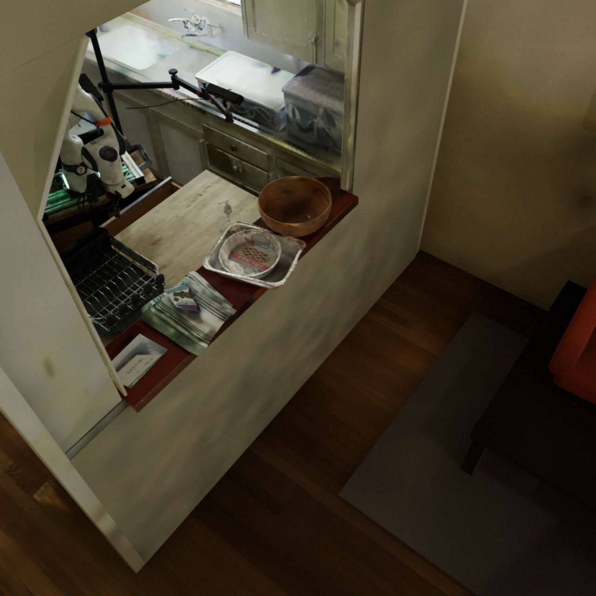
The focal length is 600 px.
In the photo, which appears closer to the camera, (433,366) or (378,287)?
(433,366)

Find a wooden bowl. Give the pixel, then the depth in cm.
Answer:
[305, 197], 237.6 cm

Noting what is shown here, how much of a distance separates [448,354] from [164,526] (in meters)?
1.680

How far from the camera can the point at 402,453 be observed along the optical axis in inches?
112.75

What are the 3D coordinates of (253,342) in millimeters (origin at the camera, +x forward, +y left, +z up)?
(2409, 180, -182)

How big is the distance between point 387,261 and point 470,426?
97.7 centimetres

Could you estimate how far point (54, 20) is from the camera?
43.56 inches

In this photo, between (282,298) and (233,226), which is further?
(282,298)

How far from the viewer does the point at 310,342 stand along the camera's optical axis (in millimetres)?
2926

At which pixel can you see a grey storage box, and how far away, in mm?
(314, 88), 2827 mm

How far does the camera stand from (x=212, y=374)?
2249 mm

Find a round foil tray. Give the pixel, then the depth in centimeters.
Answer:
[240, 252], 223.7 centimeters

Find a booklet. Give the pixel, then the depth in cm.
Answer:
(141, 356), 195.6 cm

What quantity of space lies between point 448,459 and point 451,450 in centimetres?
5.6

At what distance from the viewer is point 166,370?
1.922 m

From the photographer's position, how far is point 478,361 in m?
3.189

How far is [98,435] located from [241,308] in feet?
2.036

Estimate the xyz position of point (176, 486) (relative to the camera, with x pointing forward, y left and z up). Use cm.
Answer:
(245.4, 50.1, -77.5)

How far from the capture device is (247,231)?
7.349 feet

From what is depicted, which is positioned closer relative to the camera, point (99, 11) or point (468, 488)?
point (99, 11)

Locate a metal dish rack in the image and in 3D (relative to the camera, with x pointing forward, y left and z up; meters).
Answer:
[141, 261], at (2.350, 0.616, 0.144)

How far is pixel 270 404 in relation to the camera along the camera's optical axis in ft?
9.469
